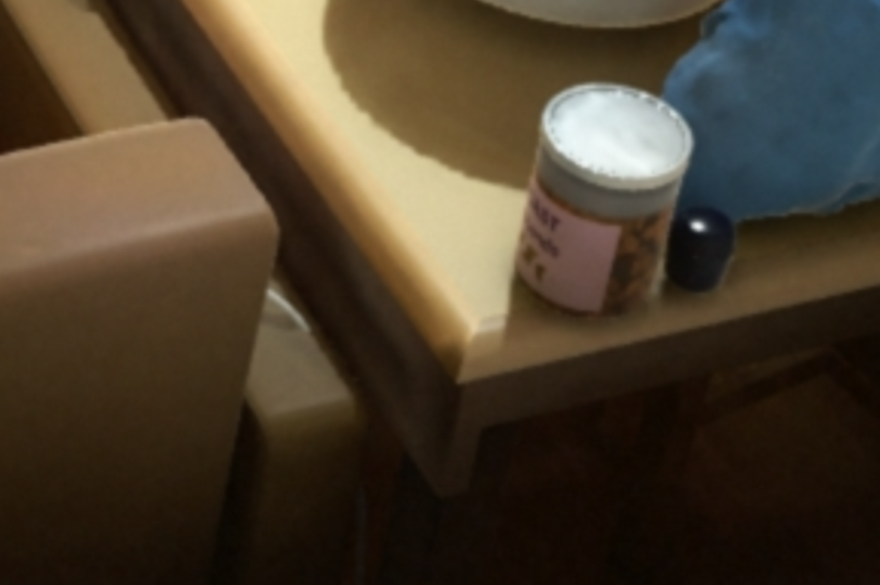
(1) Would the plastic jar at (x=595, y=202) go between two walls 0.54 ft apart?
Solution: Yes.
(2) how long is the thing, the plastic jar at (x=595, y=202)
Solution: 0.5 ft.
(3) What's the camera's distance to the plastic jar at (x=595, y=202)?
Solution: 5.7 ft.
